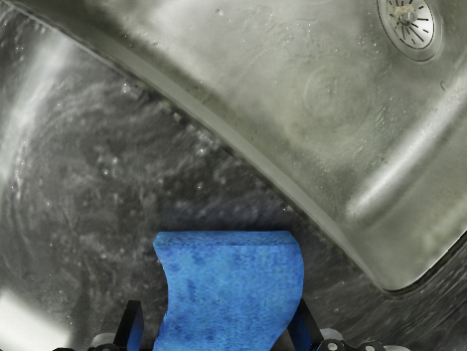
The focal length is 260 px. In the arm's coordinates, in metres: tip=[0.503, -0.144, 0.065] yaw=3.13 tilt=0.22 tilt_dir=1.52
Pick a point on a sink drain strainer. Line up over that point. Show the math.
Sink drain strainer: pixel (401, 8)
Spot straight below the gripper: (214, 292)
Offset right in the image ≈ 0.236 m
Offset up in the image ≈ 0.252 m
Image right, in the arm's axes = (cos(yaw), sin(yaw)) = (cos(3.13), sin(3.13)) = (-1.000, 0.012)
Image up, in the arm's axes = (-sin(yaw), cos(yaw)) = (-0.012, -1.000)
Move = offset right × image right + offset up × image up = 0.236 × (-1.000, 0.012) + 0.252 × (-0.012, -1.000) = (-0.239, -0.249) m
Target = tip + move = (0.503, -0.144) + (-0.239, -0.249) = (0.264, -0.393) m
Length of the move = √((-0.239)² + (-0.249)²) = 0.345 m
Lined up already (within 0.02 m)? 0.345 ≥ 0.02, so no
